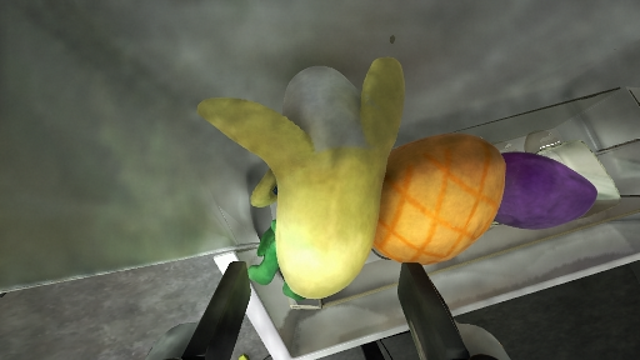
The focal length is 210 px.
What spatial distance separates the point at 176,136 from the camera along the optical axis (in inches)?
5.08

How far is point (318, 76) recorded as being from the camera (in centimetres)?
10.0

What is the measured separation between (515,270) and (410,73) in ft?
0.615

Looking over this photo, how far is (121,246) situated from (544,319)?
206.8 centimetres

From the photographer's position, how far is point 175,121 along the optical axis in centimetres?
13.0

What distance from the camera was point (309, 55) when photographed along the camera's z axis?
121mm

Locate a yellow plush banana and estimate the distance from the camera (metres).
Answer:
(324, 178), 0.089 metres

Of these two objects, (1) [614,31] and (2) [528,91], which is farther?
(2) [528,91]

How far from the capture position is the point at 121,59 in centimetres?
9.1

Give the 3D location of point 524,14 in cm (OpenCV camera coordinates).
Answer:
(12.8, -10.4, 13.4)

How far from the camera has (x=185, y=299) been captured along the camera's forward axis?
4.356 feet

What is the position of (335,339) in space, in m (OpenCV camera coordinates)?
(0.011, 0.113, 0.152)

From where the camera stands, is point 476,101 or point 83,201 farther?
point 476,101

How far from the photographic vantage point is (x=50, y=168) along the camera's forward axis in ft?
0.207

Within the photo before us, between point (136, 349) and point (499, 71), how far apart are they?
6.499ft

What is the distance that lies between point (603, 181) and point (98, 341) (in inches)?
84.78

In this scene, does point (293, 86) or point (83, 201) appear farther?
point (293, 86)

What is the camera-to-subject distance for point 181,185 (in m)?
0.125
